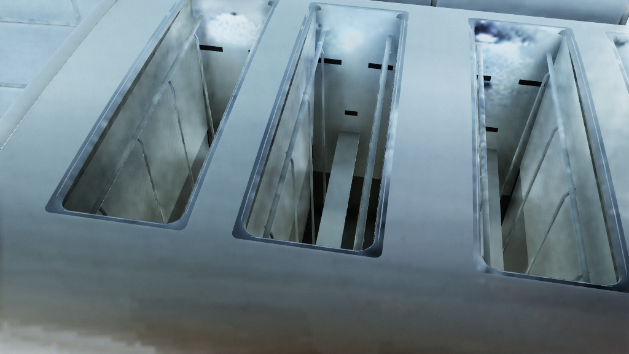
Check: the surface at (190, 141) nearer than 10 centimeters to camera? Reply YES or NO.
NO

Check: the surface at (414, 52) nearer than 20 centimeters to camera? Reply YES or NO.
NO

Check: the surface at (446, 203) nearer than 40 centimeters to camera? Reply YES or NO.
YES

Check: the surface at (35, 189) nearer than 28 centimeters to camera? Reply YES or NO.
YES

Check: the surface at (32, 18) nearer than 50 centimeters to camera? Reply YES or NO.
YES

Check: the surface at (485, 99) nearer than 13 centimeters to camera? Reply YES or NO.
NO

